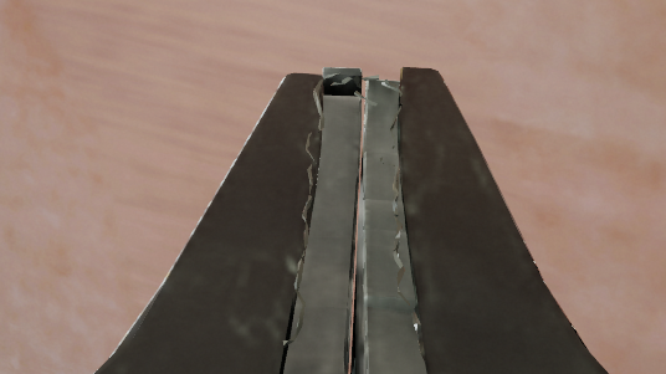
remaining end effector advance to the spot at pixel 580,232 (mm)? Answer: 150 millimetres
Relative to my fingertips, how far to the side is the spot at pixel 580,232 (mm)? Answer: 46 millimetres right
